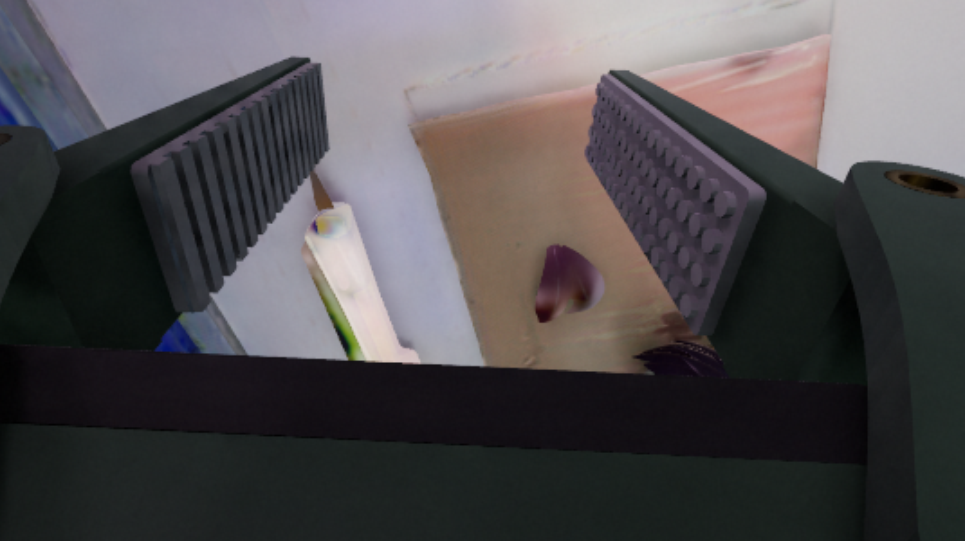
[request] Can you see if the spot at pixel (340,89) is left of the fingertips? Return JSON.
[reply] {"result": true}
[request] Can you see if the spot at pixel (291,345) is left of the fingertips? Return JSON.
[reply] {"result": true}
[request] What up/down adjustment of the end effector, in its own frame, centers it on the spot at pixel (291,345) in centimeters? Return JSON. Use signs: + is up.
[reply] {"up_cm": -17.4}
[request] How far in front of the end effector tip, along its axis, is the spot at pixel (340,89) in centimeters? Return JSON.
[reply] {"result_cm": 9.3}
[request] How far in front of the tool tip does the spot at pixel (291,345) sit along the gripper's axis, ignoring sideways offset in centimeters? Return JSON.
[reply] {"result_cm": 9.3}
